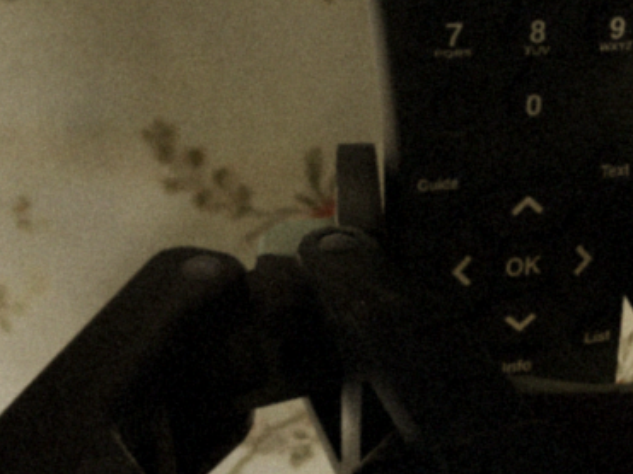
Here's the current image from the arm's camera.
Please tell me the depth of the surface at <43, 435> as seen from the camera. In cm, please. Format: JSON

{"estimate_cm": 8.7}

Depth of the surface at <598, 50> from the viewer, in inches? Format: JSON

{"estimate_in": 5.2}

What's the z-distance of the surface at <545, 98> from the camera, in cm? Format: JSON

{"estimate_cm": 13.3}

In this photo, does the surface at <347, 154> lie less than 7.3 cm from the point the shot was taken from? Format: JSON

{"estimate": false}

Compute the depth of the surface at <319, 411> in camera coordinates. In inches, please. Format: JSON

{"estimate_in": 4.9}

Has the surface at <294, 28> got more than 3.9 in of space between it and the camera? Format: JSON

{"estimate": true}

